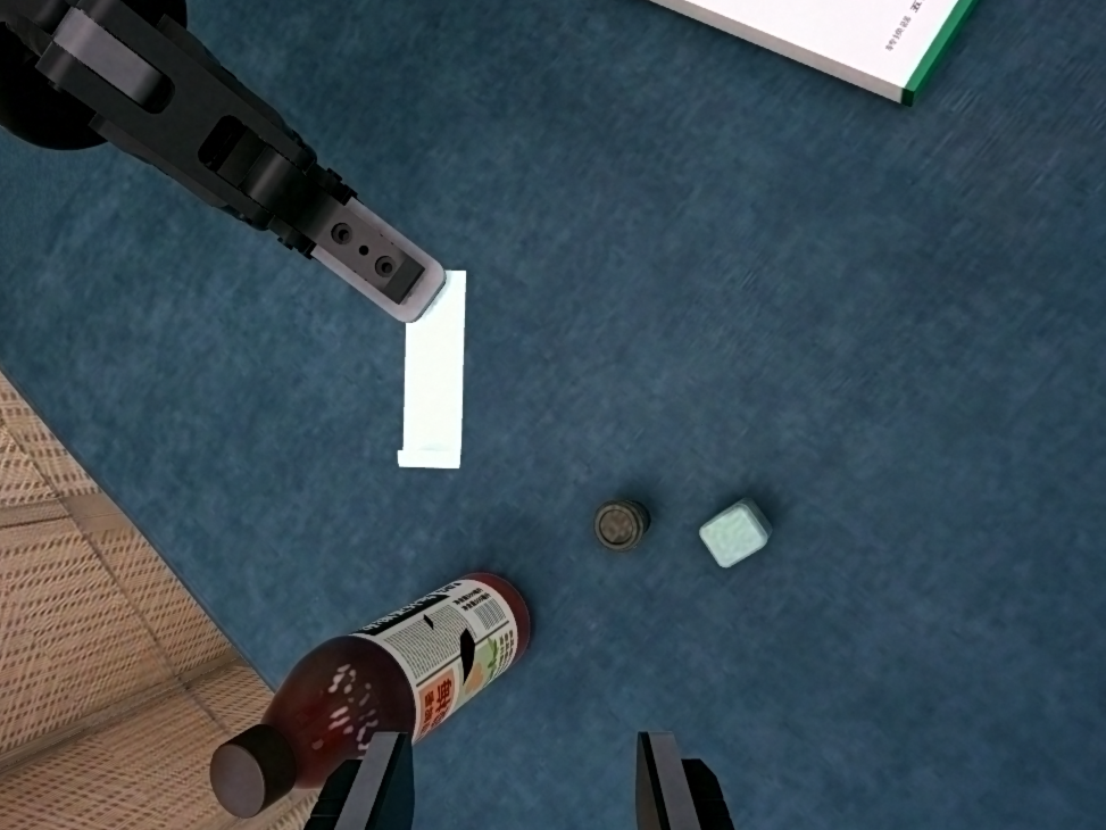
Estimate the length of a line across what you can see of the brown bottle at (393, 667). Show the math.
True span ≈ 6.0 cm
Edges: (372, 622), (426, 734)
Span in the image = √((426 - 372)² + (734 - 622)²) = 124 px
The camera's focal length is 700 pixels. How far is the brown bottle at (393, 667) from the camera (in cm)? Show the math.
Depth = focal length · true span / span in the image = 700 · 6.0 / 124 = 33.9 cm
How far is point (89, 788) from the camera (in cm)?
105.7
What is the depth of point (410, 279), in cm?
21.2
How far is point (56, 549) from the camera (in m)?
1.01
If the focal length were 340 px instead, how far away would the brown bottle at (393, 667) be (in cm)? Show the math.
Depth = focal length · true span / span in the image = 340 · 6.0 / 124 = 16.5 cm
